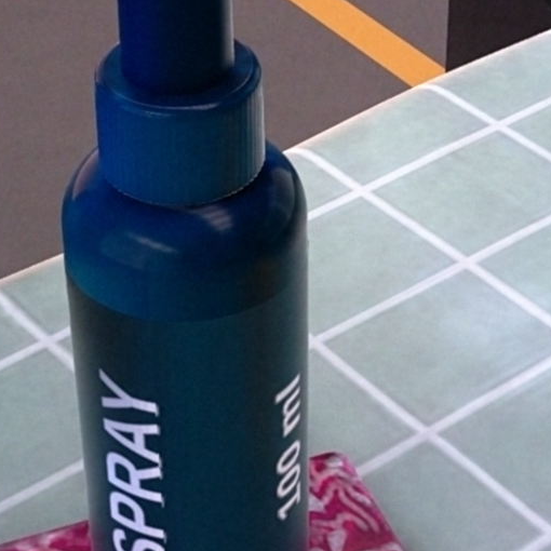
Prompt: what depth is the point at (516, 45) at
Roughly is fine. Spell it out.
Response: twenty-two inches

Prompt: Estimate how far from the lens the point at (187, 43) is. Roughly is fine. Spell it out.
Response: twelve inches

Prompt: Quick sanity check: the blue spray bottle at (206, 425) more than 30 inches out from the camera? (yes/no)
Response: no

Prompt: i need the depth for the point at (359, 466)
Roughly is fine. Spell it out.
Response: sixteen inches

